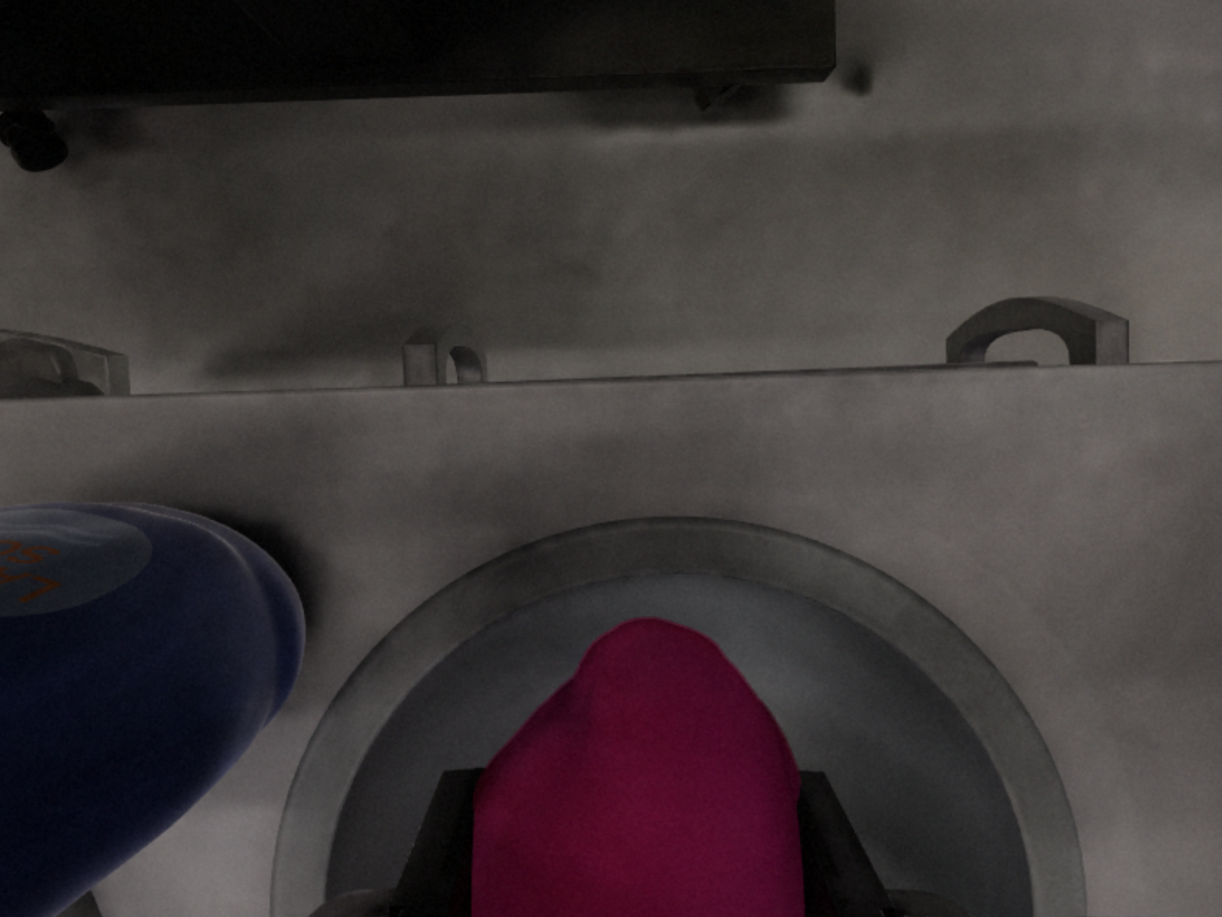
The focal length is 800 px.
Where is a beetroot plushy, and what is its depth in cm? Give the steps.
Pixel: (628, 908)
Endpoints: (471, 916), (804, 907)
Size in the image = sqrt((804 - 471)^2 + (916 - 907)^2) = 333 px
Physical size ≈ 4.7 cm
Distance from the camera = focal length * physical size / size in the image = 800 * 4.7 / 333 = 11.3 cm
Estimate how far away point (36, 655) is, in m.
0.10
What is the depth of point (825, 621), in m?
0.19
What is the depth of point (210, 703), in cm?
11.5
